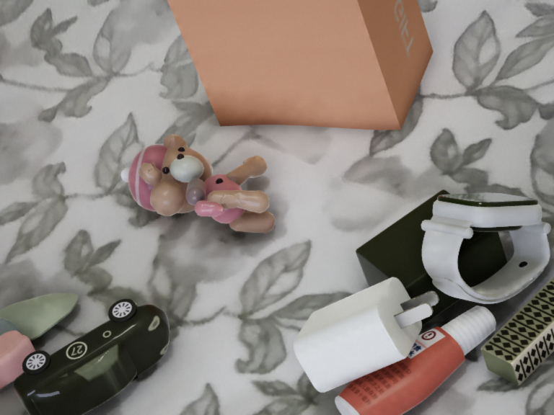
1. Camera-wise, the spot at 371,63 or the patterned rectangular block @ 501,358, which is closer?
patterned rectangular block @ 501,358
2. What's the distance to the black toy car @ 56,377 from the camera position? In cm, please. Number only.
81.4
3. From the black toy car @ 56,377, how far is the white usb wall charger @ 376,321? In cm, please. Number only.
15.2
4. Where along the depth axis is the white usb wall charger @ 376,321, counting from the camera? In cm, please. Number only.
75.7
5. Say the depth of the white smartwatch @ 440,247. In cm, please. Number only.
77.8
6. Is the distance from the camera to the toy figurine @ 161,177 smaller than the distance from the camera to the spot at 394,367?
nope
